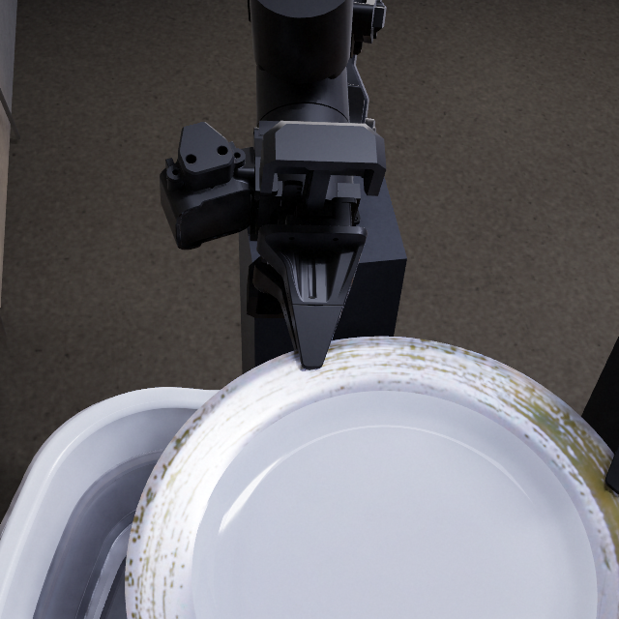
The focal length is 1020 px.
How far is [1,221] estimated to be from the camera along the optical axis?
2.030 metres

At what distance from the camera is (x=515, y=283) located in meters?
2.047

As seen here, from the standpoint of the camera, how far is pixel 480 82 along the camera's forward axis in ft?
7.942

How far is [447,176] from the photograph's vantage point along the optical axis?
7.300 ft

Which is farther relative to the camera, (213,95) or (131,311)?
(213,95)

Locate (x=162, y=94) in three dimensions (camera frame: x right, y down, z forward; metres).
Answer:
(-0.340, -0.495, 2.354)

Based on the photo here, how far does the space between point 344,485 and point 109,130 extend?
6.131 ft

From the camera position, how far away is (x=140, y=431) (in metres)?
0.596

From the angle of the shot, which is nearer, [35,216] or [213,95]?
[35,216]

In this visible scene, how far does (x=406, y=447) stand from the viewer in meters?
0.545

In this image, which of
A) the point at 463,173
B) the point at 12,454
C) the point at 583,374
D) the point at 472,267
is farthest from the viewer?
the point at 463,173

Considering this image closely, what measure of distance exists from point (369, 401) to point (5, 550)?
206 millimetres

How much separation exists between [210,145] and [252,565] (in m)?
0.225

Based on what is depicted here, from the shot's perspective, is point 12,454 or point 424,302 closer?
point 12,454

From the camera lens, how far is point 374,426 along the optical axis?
55.2cm

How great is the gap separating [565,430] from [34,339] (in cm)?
152.9

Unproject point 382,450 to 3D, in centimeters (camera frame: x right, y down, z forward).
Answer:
(3.9, 7.5, 54.4)

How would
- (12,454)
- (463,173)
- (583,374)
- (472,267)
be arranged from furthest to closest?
(463,173), (472,267), (583,374), (12,454)

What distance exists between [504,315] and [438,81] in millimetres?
697

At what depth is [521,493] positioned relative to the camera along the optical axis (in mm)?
530

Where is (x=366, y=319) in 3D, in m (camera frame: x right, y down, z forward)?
(0.055, 0.010, 0.994)

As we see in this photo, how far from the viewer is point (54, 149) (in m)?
2.231

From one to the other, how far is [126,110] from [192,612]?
1.960 m
